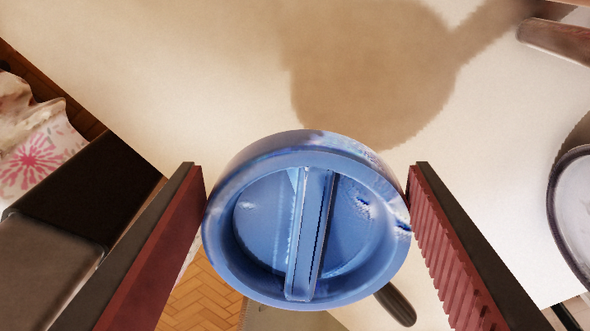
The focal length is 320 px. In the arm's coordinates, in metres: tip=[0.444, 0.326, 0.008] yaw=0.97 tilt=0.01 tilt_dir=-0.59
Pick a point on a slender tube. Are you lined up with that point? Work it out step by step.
Slender tube: pixel (587, 42)
Where the gripper would land: (306, 114)
Offset right in the image ≈ 0.114 m
Offset up in the image ≈ 0.054 m
Image right, in the arm's axes = (cos(yaw), sin(yaw)) = (cos(0.97), sin(0.97)) = (0.565, 0.825)
Image up, in the arm's axes = (-sin(yaw), cos(yaw)) = (-0.825, 0.565)
Move = offset right × image right + offset up × image up = 0.114 × (0.565, 0.825) + 0.054 × (-0.825, 0.565) = (0.020, 0.125) m
New position = tip + move = (0.444, 0.326) + (0.020, 0.125) = (0.464, 0.451) m
Length of the move = √(0.020² + 0.125²) = 0.127 m
Lined up (within 0.02 m)? 0.127 ≥ 0.02, so no
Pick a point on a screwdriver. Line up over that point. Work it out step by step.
Screwdriver: pixel (400, 303)
Where the gripper would land: (306, 114)
Offset right in the image ≈ 0.074 m
Offset up in the image ≈ -0.153 m
Image right, in the arm's axes = (cos(yaw), sin(yaw)) = (cos(0.97), sin(0.97)) = (0.565, 0.825)
Image up, in the arm's axes = (-sin(yaw), cos(yaw)) = (-0.825, 0.565)
Move = offset right × image right + offset up × image up = 0.074 × (0.565, 0.825) + (-0.153) × (-0.825, 0.565) = (0.168, -0.025) m
New position = tip + move = (0.444, 0.326) + (0.168, -0.025) = (0.612, 0.301) m
Length of the move = √(0.168² + (-0.025)²) = 0.170 m
Lined up before the move (within 0.02 m)? 0.170 ≥ 0.02, so no
